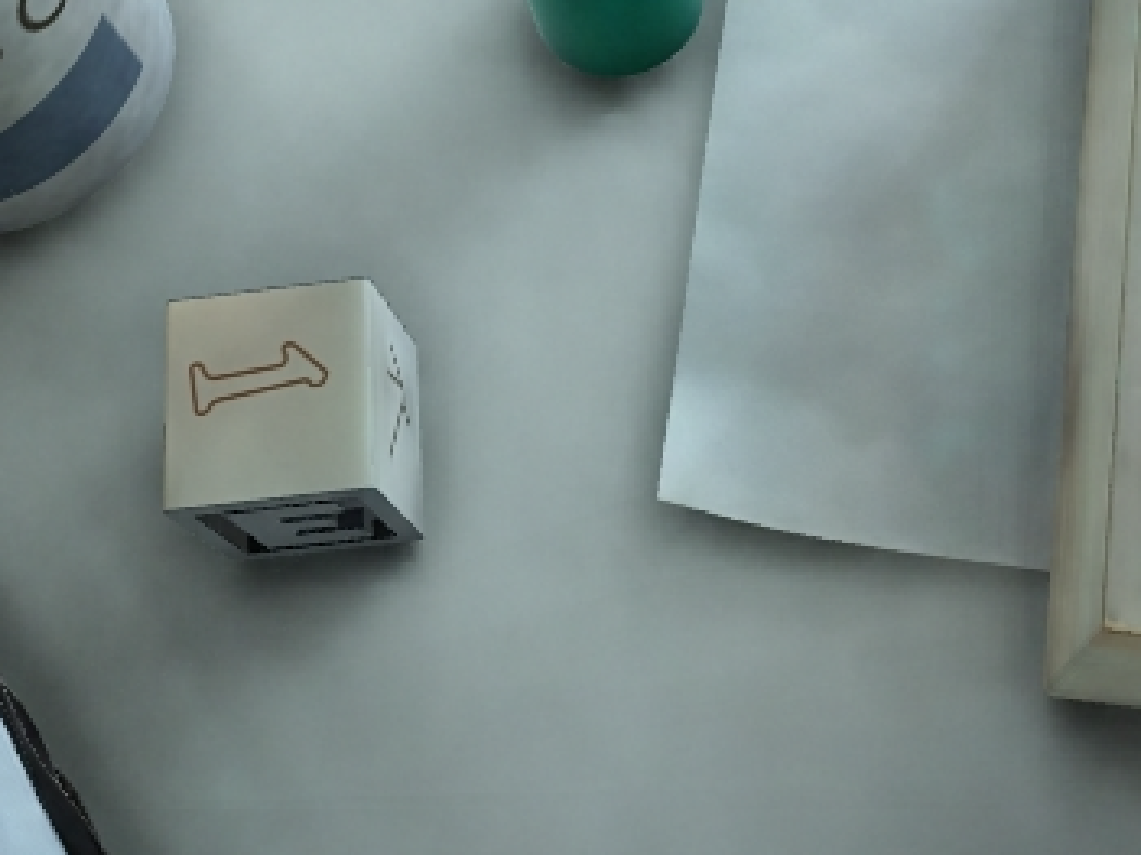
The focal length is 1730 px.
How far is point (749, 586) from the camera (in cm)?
25.1
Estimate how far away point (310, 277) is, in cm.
27.7
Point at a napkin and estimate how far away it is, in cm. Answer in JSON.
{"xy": [853, 417], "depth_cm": 25.3}
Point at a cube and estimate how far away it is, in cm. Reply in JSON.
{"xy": [290, 424], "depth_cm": 23.5}
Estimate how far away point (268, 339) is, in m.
0.240
